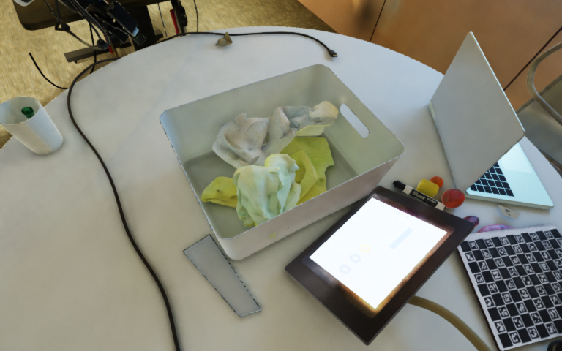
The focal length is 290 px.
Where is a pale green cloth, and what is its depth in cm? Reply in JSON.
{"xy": [277, 175], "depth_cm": 49.9}
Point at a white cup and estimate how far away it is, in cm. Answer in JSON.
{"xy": [41, 135], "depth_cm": 61.2}
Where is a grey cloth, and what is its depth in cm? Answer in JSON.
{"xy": [258, 136], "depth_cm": 62.0}
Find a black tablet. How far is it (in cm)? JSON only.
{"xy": [395, 243], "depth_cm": 53.4}
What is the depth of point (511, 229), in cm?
63.8
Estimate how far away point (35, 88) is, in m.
1.722
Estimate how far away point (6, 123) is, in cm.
60.0
